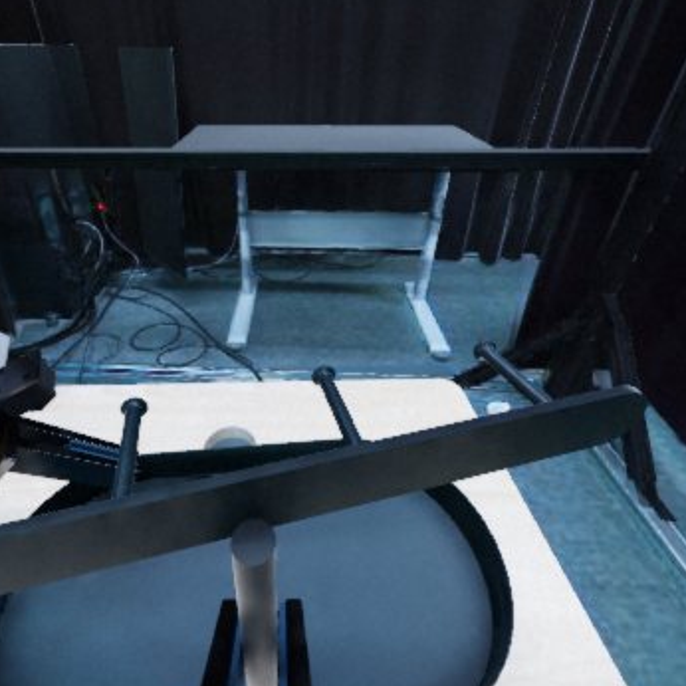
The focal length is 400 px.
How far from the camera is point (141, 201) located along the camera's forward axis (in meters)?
1.635

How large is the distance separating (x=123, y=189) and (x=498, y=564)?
6.515 ft

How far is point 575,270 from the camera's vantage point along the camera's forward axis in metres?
1.283

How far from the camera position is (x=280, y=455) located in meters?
0.315

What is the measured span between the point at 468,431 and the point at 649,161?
3.727 feet

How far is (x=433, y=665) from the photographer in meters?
0.252

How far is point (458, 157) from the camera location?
3.011ft

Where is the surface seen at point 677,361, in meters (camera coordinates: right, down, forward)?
(0.935, 0.027, 1.344)

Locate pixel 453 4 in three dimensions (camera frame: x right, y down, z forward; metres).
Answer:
(0.410, -1.315, 1.455)

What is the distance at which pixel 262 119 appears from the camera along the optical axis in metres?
1.650

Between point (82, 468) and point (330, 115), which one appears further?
point (330, 115)

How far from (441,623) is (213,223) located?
190.7 cm

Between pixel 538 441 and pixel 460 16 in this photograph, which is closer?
pixel 538 441

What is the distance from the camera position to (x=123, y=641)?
227 mm

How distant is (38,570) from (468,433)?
115 mm

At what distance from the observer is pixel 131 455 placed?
11.2 centimetres

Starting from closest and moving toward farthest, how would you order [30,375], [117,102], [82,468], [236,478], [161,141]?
[236,478], [30,375], [82,468], [161,141], [117,102]

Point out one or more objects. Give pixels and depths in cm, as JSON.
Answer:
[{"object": "black stand", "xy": [373, 583], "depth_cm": 27.7}]
